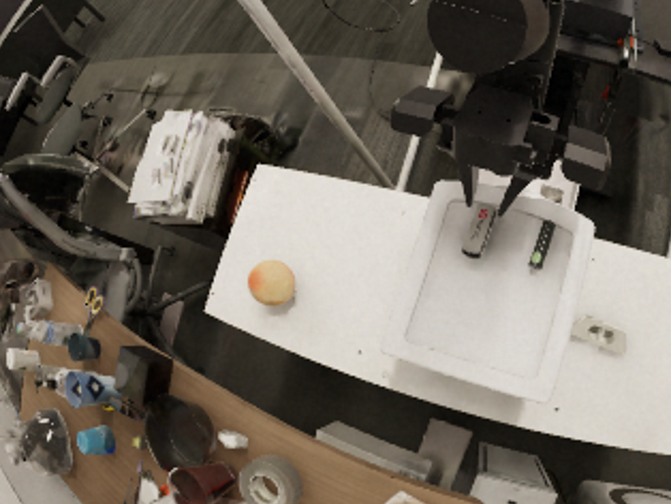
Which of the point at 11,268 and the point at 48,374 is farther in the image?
the point at 11,268

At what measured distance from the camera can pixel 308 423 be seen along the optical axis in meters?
1.362

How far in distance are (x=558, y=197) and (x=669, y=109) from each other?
4.592ft

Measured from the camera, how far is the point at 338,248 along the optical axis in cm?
60.9

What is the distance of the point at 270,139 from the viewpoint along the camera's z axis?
67.43 inches

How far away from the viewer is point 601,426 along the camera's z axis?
0.401m

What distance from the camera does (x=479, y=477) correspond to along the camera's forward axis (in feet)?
2.565

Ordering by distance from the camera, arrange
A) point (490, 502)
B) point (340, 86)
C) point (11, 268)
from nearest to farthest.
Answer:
1. point (490, 502)
2. point (11, 268)
3. point (340, 86)

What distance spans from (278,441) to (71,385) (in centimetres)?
54.2

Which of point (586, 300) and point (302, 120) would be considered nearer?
point (586, 300)

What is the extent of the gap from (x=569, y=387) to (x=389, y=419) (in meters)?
0.929

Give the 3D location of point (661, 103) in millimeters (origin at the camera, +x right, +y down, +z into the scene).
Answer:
(1369, -655, 1114)

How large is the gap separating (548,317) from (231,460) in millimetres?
651

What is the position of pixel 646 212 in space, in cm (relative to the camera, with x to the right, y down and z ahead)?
(114.0, -14.7, 107.0)

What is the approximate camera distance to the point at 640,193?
1094 millimetres

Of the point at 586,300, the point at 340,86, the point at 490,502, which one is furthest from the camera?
the point at 340,86

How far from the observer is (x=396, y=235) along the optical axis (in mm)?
580

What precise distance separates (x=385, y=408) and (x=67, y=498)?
1.150 m

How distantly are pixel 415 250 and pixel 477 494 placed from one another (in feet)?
2.510

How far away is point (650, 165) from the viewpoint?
1.094 m

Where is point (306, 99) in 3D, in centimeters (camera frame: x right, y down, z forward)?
(-15.8, -73.1, 174.4)

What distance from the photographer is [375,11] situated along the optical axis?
1765 millimetres
